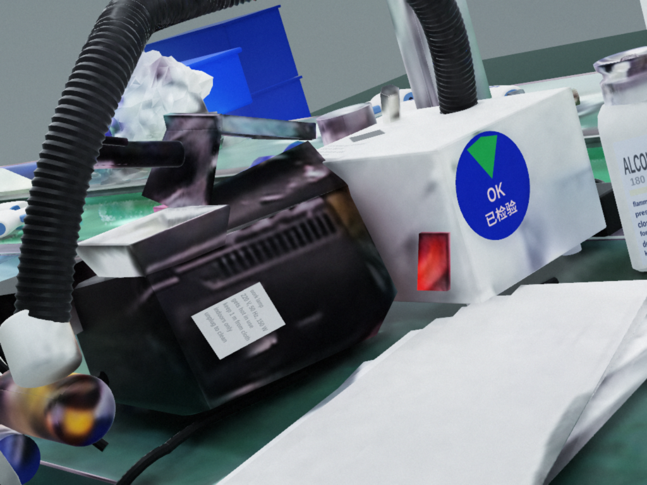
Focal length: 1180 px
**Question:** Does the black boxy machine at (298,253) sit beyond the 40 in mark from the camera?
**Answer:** No.

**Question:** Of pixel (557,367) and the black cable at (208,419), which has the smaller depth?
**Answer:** pixel (557,367)

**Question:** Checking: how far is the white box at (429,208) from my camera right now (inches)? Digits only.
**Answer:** 27.0

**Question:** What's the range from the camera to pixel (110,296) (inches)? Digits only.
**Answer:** 26.9

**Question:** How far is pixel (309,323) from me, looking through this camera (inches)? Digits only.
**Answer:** 26.9

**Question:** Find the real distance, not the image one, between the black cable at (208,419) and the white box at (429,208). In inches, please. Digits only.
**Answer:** 7.0

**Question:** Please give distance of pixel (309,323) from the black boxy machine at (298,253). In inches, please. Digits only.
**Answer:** 1.7

